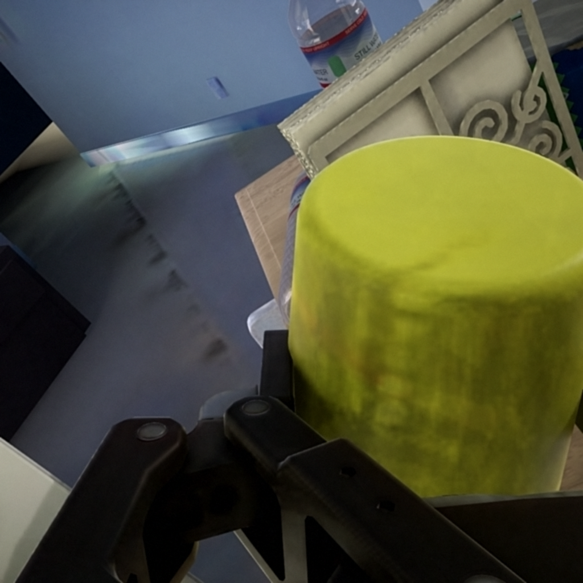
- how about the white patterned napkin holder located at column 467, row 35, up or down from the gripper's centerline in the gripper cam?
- Up
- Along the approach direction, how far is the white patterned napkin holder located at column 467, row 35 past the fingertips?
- 24.8 centimetres
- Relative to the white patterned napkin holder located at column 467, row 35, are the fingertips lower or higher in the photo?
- Lower
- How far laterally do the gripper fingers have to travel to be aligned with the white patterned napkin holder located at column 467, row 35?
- Right 7.5 centimetres
